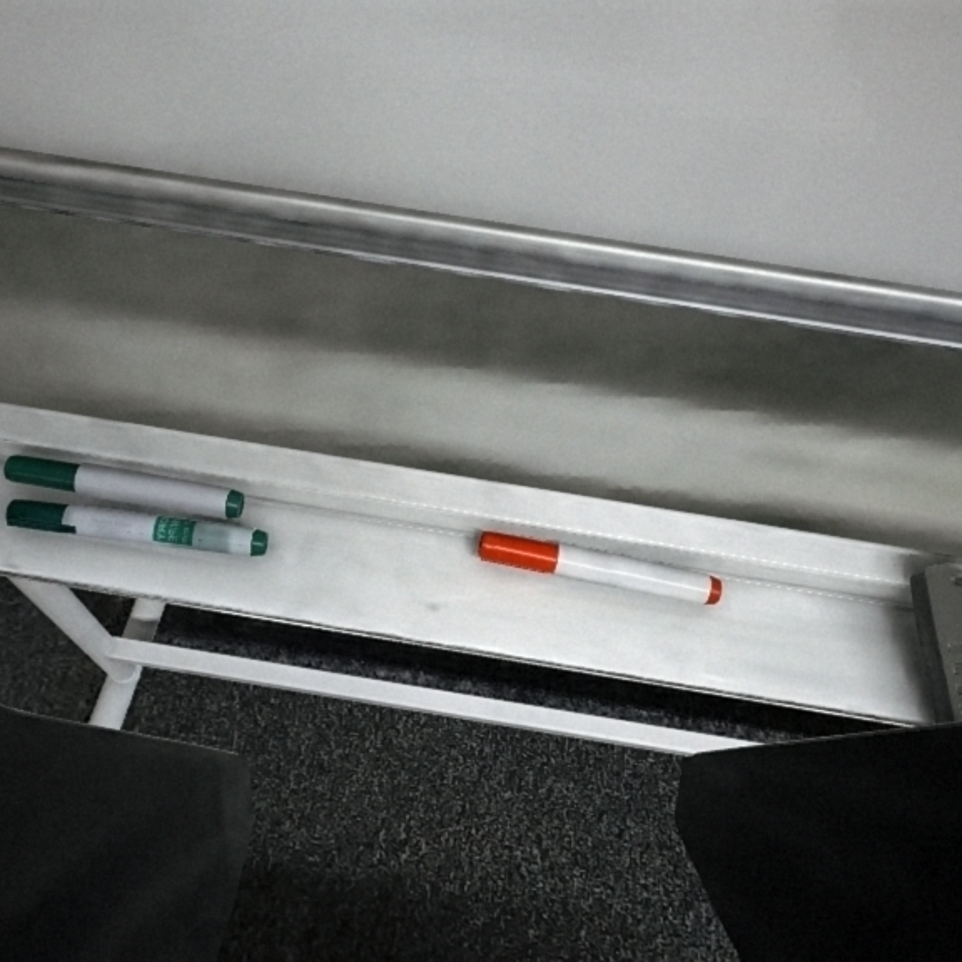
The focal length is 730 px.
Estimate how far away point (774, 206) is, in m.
0.209
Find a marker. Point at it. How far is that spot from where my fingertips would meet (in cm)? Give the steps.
Where the fingertips would meet: pixel (464, 785), depth ≈ 10.2 cm
Marker: pixel (251, 538), depth ≈ 40.5 cm
Ahead = object depth − fingertip depth = 40.5 − 10.2 = 30.3 cm
Right of the fingertips ≈ -9.2 cm
Down from the fingertips ≈ -1.1 cm
Distance = √(ahead² + right² + down²) = √(30.3² + (-9.2)² + (-1.1)²) = 31.7 cm
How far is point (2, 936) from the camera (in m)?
0.042
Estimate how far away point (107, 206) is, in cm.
24.0
